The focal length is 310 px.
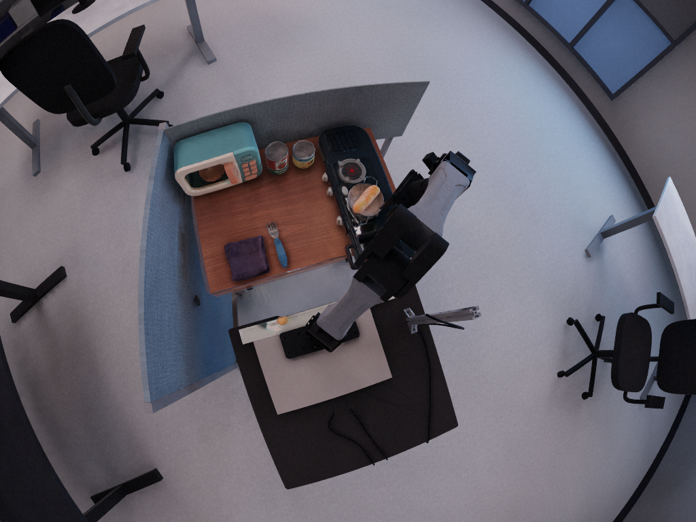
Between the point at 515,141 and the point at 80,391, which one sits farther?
the point at 515,141

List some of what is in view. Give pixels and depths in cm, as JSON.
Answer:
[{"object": "yellow elongated food", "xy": [366, 199], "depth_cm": 77.5}, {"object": "tomato sauce can", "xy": [279, 160], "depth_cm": 79.1}, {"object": "purple cloth", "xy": [250, 250], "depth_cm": 78.4}]

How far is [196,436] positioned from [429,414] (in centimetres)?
121.3

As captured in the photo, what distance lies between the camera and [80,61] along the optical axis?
28.27 inches

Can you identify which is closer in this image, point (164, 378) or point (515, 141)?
point (164, 378)

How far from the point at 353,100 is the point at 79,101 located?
51.40 inches

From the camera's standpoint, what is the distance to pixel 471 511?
4.384 feet

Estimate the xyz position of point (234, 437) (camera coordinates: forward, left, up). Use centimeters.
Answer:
(128.8, 57.1, -88.5)

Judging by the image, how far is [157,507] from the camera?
109.3 cm

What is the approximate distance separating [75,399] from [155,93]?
6.531ft

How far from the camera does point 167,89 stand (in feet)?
5.46

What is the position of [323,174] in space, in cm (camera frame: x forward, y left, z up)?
(85.4, 6.9, 24.9)

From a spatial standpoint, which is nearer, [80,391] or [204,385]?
[204,385]

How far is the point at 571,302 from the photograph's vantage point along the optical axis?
1746mm

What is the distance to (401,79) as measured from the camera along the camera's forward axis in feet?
6.37

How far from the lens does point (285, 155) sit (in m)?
0.80

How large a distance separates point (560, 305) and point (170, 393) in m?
2.18

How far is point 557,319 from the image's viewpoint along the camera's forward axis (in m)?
1.70
